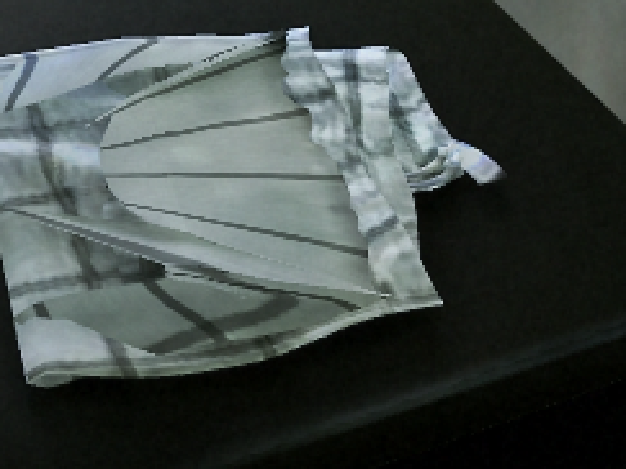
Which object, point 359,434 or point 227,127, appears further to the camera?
point 227,127

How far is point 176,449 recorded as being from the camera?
542 millimetres

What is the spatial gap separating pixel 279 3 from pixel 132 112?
0.094m

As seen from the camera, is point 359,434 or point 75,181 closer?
point 359,434

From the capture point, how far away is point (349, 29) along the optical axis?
0.697 m

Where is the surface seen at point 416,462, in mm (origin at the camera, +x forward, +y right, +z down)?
(610, 30, 66)

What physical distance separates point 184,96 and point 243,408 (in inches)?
4.93

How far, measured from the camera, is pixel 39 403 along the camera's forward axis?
0.552 m

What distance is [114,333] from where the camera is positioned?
0.563m

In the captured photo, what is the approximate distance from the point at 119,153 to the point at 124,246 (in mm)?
43

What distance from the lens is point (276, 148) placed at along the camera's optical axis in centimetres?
62.8

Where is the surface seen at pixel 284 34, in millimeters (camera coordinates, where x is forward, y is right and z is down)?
(672, -9, -64)

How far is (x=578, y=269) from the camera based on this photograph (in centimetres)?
61.0

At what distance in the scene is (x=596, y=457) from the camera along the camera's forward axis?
657 millimetres

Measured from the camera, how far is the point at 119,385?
0.559 metres

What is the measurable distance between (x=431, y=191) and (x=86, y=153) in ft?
0.338

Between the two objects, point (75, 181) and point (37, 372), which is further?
point (75, 181)
